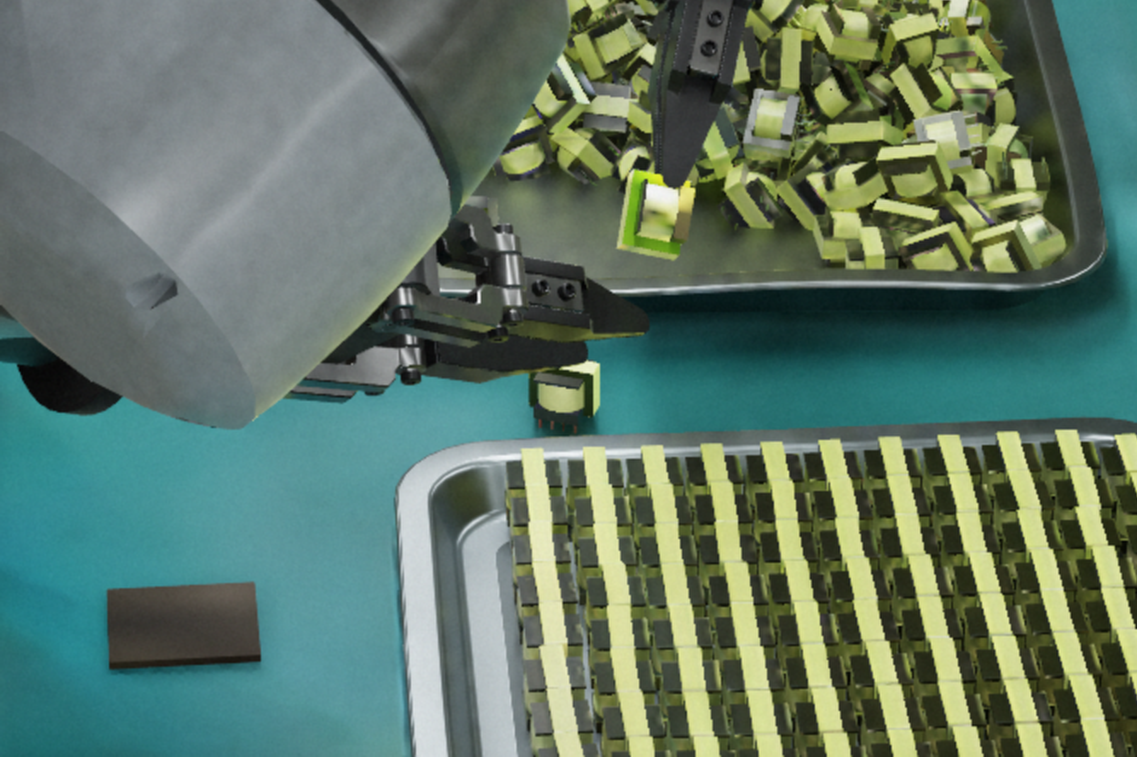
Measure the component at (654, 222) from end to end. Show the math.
Real size: about 2.4 cm
Endpoints: (649, 255), (662, 179)
Size in pixels = sqrt((662 - 649)^2 + (255 - 179)^2) = 77 px
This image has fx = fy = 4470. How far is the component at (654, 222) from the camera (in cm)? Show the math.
Distance = focal length * real size / size in pixels = 4470 * 2.4 / 77 = 139.3 cm
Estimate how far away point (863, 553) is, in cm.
149.8
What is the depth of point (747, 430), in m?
1.58
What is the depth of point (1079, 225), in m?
1.68
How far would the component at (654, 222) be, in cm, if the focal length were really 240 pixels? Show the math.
Distance = focal length * real size / size in pixels = 240 * 2.4 / 77 = 7.5 cm
